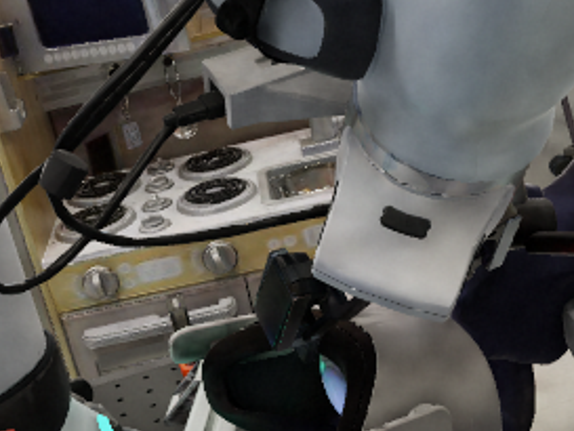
What's the camera depth reading for point (221,194)? Tell me briefly.
It's 1.72 metres away.
Let me know the depth of the toy kitchen fixture at (263,186). Tell me briefly.
1.76 metres, roughly.
Tell me if point (247,175) is farther away than point (451,198). Yes or no?
Yes.
What's the depth of point (95,301) in this frame? Tell me briefly.
It's roughly 1.68 metres from the lens.
Point (558,408) or point (360,9): which one is nearer the camera? Tell me briefly.
Point (360,9) is the nearer one.
Can you tell how far point (261,89) is from the camera? Tell me briefly.
That's 0.52 metres.
